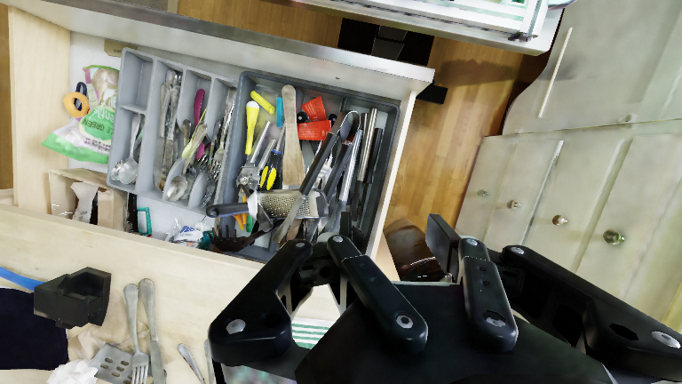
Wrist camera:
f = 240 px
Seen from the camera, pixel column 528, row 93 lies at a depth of 37 in.
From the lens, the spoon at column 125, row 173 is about 22 in away.
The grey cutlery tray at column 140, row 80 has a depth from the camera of 22 in.
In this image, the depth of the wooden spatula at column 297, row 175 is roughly 21 in.
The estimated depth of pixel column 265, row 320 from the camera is 3 in.
